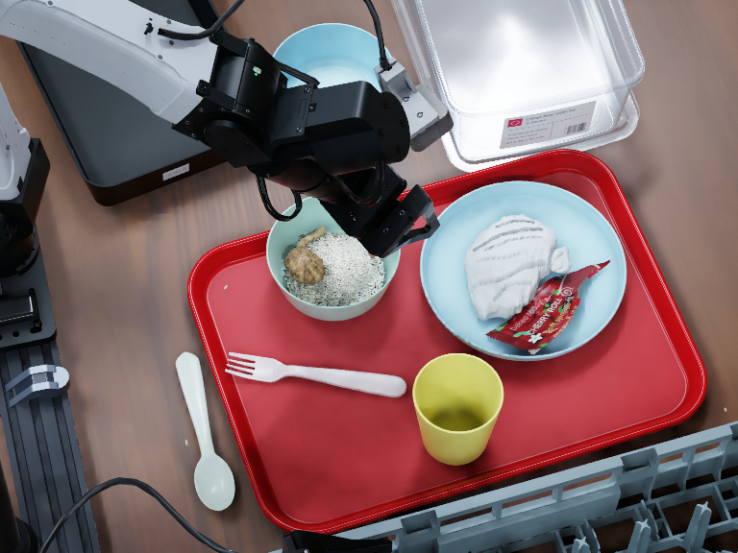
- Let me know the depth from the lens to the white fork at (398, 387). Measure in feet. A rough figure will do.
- approximately 6 ft
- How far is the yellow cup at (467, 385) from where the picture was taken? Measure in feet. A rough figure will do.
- approximately 6 ft
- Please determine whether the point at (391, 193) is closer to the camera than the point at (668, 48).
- yes
